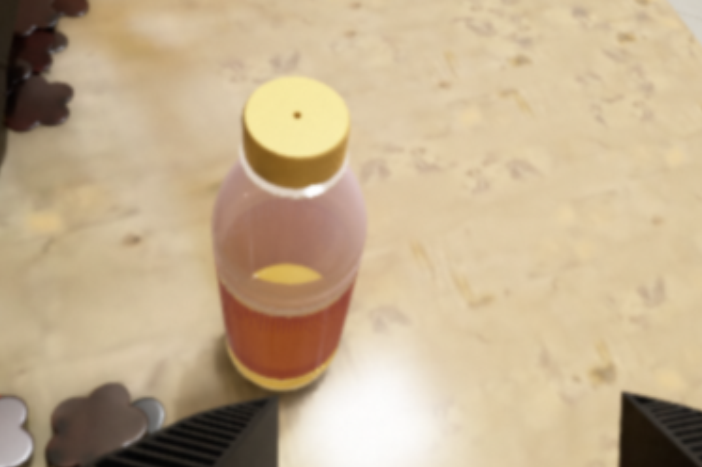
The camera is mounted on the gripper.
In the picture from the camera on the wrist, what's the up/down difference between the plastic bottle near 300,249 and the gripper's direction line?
up 38 mm
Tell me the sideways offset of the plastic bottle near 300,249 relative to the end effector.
left 44 mm
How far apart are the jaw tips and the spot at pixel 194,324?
approx. 209 mm
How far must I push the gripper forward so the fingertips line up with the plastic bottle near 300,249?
approx. 47 mm
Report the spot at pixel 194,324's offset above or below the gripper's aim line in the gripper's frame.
down 15 mm
